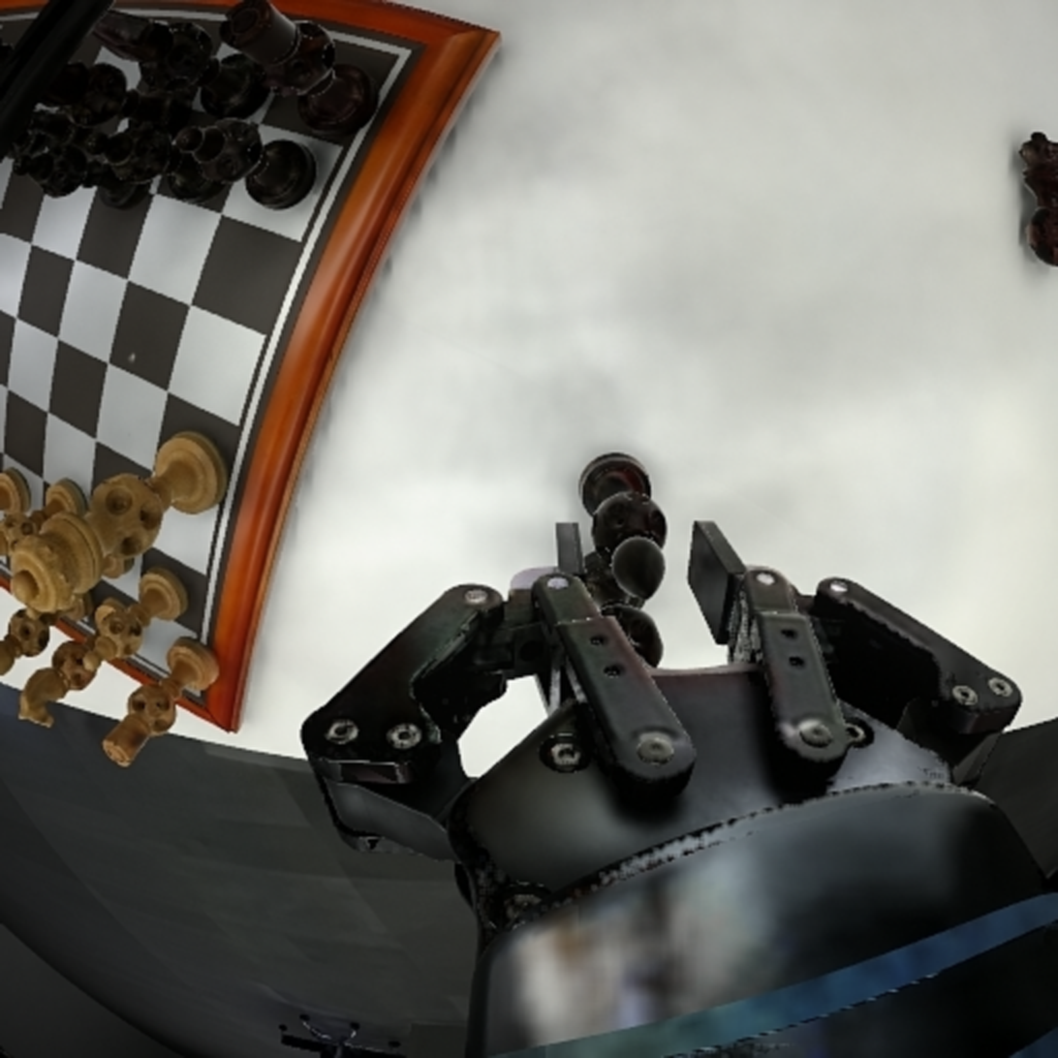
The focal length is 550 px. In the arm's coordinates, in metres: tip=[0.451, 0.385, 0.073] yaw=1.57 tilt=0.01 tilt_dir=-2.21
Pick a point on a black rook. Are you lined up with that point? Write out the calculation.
Black rook: at (329, 112)
Where the gripper would land: (630, 543)
Gap right in the image ≈ -0.101 m
Gap up in the image ≈ 0.152 m
Image right, in the arm's axes = (cos(yaw), sin(yaw)) = (cos(1.57), sin(1.57)) = (0.001, 1.000)
Image up, in the arm's axes = (-sin(yaw), cos(yaw)) = (-1.000, 0.001)
Move = gap right × image right + gap up × image up = -0.101 × (0.001, 1.000) + 0.152 × (-1.000, 0.001) = (-0.152, -0.101) m
Goal = tip + move = (0.451, 0.385) + (-0.152, -0.101) = (0.299, 0.284) m
Length of the move = √((-0.152)² + (-0.101)²) = 0.182 m
Lined up (within 0.02 m)? 0.182 ≥ 0.02, so no
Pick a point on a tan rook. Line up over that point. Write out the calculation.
Tan rook: at (191, 656)
Where the gripper would land: (630, 543)
Gap right in the image ≈ -0.205 m
Gap up in the image ≈ -0.076 m
Image right, in the arm's axes = (cos(yaw), sin(yaw)) = (cos(1.57), sin(1.57)) = (0.001, 1.000)
Image up, in the arm's axes = (-sin(yaw), cos(yaw)) = (-1.000, 0.001)
Move = gap right × image right + gap up × image up = -0.205 × (0.001, 1.000) + (-0.076) × (-1.000, 0.001) = (0.076, -0.205) m
Goal = tip + move = (0.451, 0.385) + (0.076, -0.205) = (0.527, 0.180) m
Length of the move = √(0.076² + (-0.205)²) = 0.219 m
Lined up already (within 0.02 m)? 0.219 ≥ 0.02, so no
